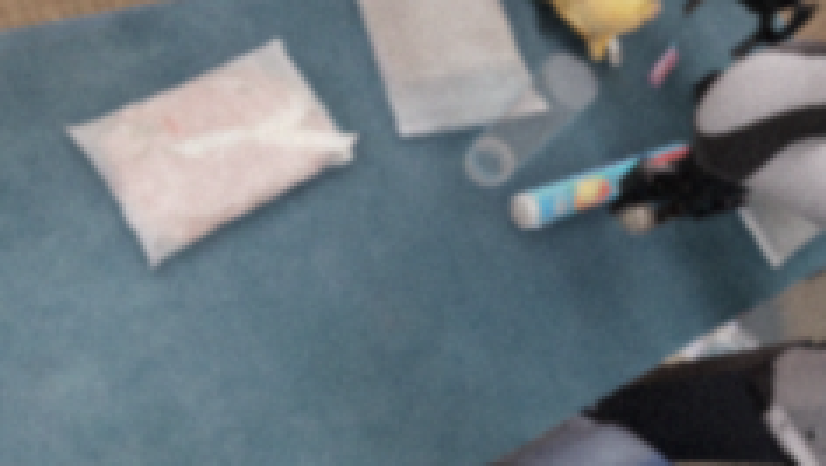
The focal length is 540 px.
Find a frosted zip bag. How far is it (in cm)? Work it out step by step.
Pixel: (162, 159)
Endpoints: (115, 194), (310, 89)
Size in the image = sqrt((310 - 115)^2 + (194 - 89)^2) = 221 px
True size ≈ 27.3 cm
Depth = focal length * true size / size in the image = 540 * 27.3 / 221 = 66.7 cm
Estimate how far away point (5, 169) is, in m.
0.597
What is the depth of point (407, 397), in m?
0.634
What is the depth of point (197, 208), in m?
0.613
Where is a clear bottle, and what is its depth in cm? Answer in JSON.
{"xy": [565, 99], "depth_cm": 55.8}
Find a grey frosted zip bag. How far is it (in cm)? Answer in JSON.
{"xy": [435, 19], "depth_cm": 76.8}
